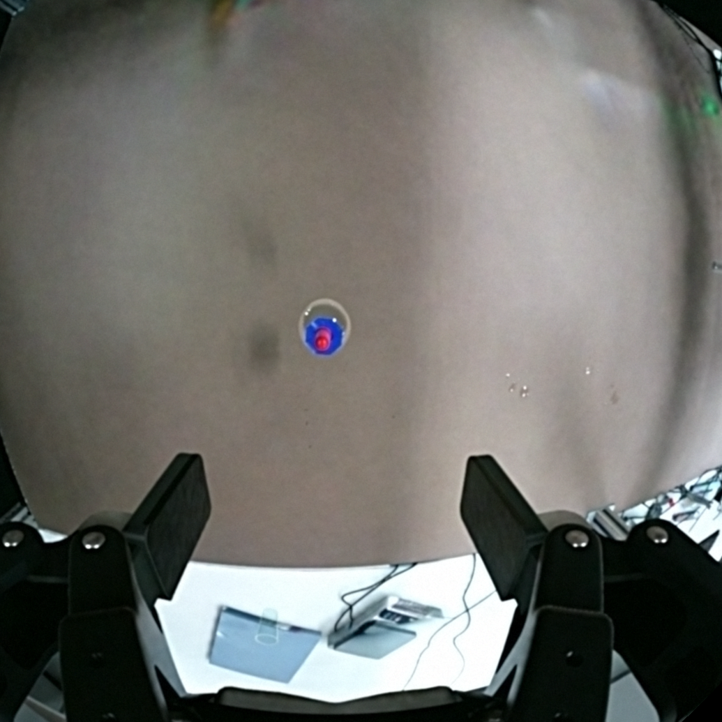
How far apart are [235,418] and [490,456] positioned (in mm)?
430

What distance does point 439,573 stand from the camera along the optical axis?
58.7 centimetres

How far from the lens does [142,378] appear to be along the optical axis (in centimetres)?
43.9

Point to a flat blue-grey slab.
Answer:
(241, 647)

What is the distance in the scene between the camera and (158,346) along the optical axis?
430mm

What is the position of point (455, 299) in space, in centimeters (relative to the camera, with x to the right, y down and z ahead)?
(12.4, -7.9, 45.1)

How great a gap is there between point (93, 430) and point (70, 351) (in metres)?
0.13

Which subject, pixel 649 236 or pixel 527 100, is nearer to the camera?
pixel 527 100

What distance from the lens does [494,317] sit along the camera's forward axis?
46.2 centimetres

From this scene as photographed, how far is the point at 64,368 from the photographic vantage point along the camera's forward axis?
0.42 meters

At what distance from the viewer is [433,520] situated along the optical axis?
54.4 cm

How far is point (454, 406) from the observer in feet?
1.61

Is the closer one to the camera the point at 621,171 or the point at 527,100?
the point at 527,100

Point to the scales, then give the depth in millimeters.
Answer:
(418,619), 579 millimeters

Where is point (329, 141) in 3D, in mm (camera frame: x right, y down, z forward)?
(-35, -270, 384)

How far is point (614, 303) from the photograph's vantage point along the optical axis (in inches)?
18.77

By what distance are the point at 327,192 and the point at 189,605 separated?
810mm

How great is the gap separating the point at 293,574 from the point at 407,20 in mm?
909
